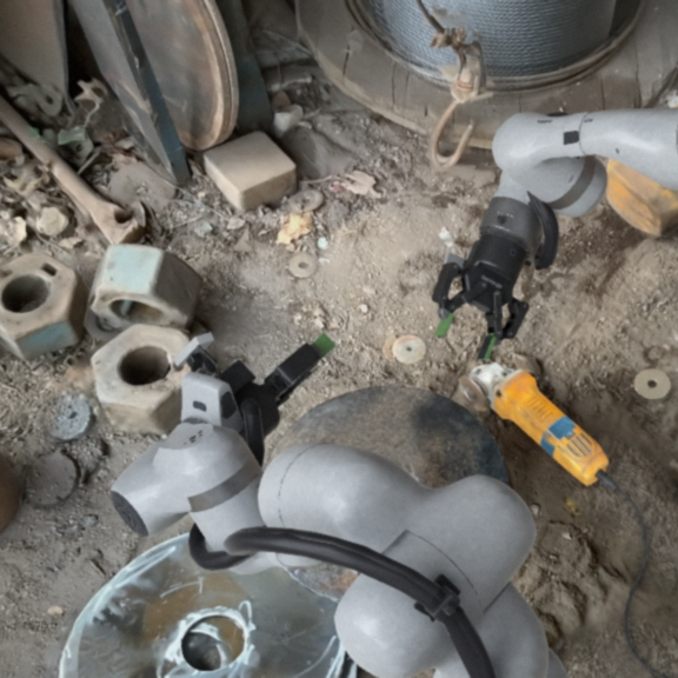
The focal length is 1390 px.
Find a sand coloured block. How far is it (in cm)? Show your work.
Location: (252, 178)
Opposite edges: (217, 185), (285, 155)
Size in the image = √((285 - 217)² + (185 - 155)²) = 74 px
True size ≈ 13.2 cm
Depth = focal length × true size / size in the image = 1390 × 13.2 / 74 = 247.9 cm
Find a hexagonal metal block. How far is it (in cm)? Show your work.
Location: (115, 299)
Opposite edges: (94, 277), (197, 303)
Size in the image = √((197 - 94)² + (303 - 277)²) = 106 px
True size ≈ 16.9 cm
Depth = focal length × true size / size in the image = 1390 × 16.9 / 106 = 221.6 cm
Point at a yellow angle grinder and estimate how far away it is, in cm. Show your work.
Location: (583, 452)
Opposite edges: (472, 370), (608, 464)
Size in the image = √((608 - 472)² + (464 - 370)²) = 165 px
True size ≈ 27.0 cm
Depth = focal length × true size / size in the image = 1390 × 27.0 / 165 = 227.5 cm
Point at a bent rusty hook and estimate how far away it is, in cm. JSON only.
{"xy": [432, 141], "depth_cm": 243.6}
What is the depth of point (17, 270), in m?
2.29
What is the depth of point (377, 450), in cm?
210.8
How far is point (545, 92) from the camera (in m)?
2.65
